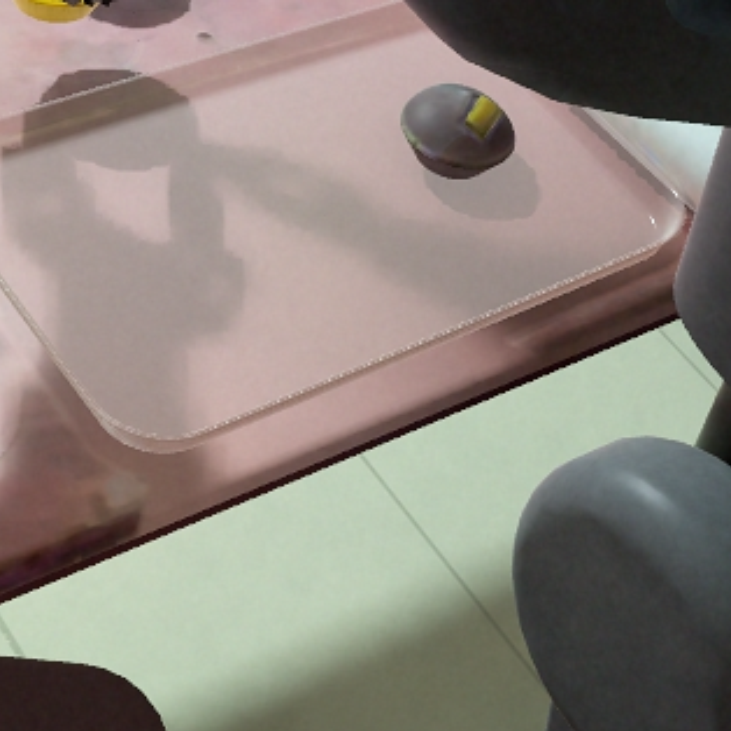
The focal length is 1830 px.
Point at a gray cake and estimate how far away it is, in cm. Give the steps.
Pixel: (464, 145)
Edge pixels: (413, 151), (500, 107)
Apparent span = sqrt((500 - 413)^2 + (151 - 107)^2) = 97 px
Physical span: about 5.3 cm
Depth = focal length * physical span / apparent span = 1830 * 5.3 / 97 = 100.0 cm
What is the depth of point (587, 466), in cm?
68.5
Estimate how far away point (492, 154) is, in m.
0.97
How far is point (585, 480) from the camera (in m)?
0.68
